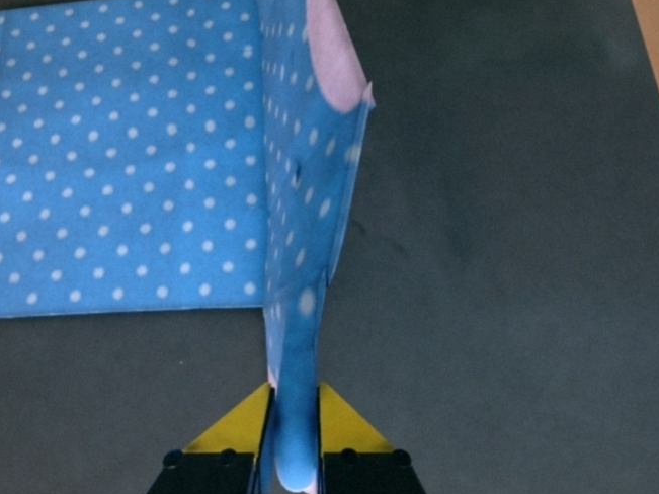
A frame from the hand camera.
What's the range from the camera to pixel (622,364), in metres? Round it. 0.23 metres.
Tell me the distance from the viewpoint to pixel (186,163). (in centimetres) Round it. 26 centimetres.
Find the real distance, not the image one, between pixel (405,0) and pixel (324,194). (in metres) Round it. 0.29 metres.
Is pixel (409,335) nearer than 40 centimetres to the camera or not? Yes.
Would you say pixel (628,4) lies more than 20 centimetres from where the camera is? Yes.
